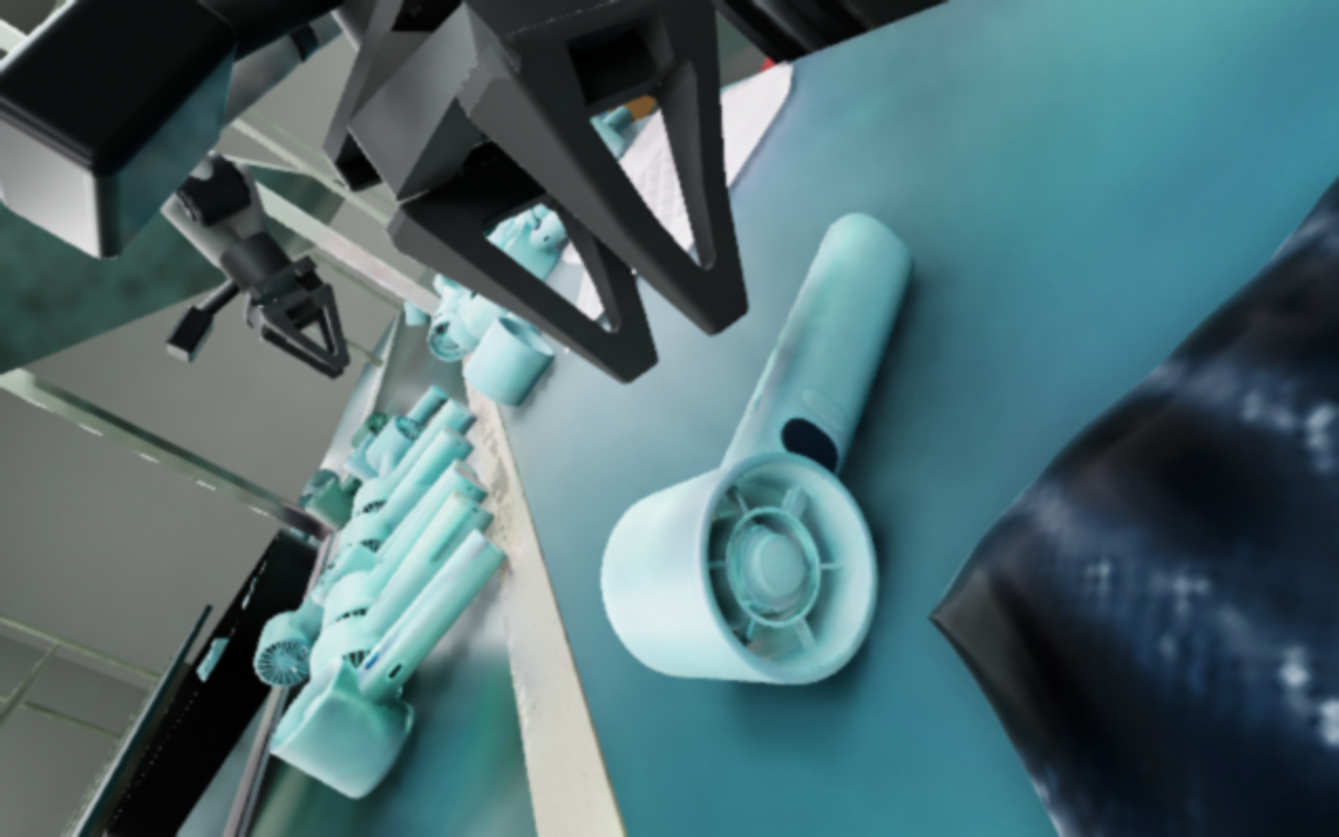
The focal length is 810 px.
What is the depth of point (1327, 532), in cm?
11.2
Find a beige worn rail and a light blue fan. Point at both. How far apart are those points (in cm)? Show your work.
Beige worn rail: at (536, 660), depth ≈ 35.2 cm
Light blue fan: at (492, 367), depth ≈ 61.5 cm
Gap across the image ≈ 16.2 cm
Depth gap = 61.5 − 35.2 = 26.3 cm
Distance = √(gap across the image² + depth gap²) = √(16.2² + 26.3²) = 30.9 cm
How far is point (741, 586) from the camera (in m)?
0.193
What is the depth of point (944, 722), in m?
0.169
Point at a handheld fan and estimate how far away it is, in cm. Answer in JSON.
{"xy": [701, 555], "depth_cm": 17.9}
